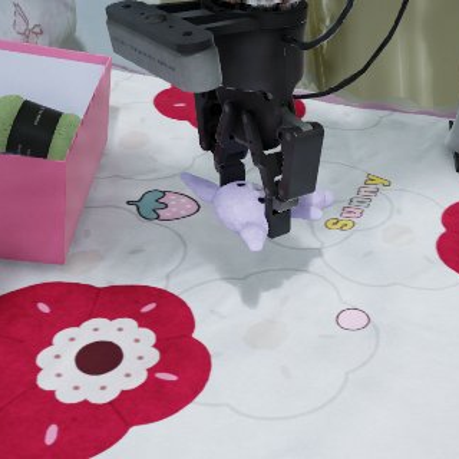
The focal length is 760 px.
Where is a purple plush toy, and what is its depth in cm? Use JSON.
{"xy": [241, 207], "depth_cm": 60.2}
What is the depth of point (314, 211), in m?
0.639
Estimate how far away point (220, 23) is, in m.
0.502
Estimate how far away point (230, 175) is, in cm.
63.8
